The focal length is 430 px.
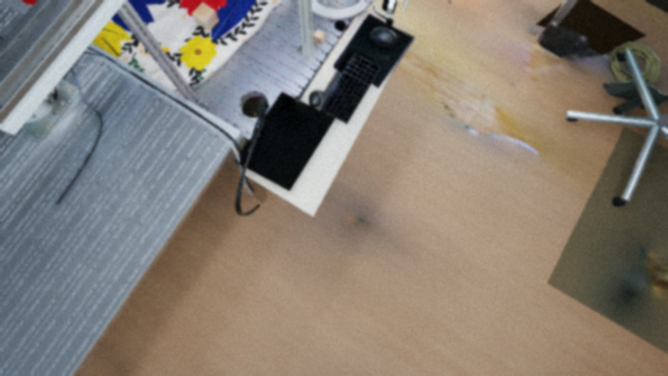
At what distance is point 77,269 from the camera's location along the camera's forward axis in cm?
133.8

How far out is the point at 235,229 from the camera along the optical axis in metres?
2.180

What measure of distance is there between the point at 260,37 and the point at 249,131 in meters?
0.366

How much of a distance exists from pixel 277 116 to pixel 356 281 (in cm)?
98.2

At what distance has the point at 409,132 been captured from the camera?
2.284 meters

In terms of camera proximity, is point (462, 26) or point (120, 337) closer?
point (120, 337)

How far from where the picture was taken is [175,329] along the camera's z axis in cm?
207.1

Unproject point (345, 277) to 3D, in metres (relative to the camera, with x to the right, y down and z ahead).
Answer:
(0.054, 0.436, 2.114)

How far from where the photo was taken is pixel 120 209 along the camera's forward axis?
1.381 m

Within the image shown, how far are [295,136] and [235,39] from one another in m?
0.448

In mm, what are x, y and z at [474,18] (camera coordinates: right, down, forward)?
(789, -951, 2437)

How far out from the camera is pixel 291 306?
208.6 cm

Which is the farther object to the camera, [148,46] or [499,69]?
[499,69]

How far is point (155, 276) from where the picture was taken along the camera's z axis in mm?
2132

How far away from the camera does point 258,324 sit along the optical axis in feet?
6.789

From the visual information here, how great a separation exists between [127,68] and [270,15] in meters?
0.543

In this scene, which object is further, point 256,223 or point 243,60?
point 256,223
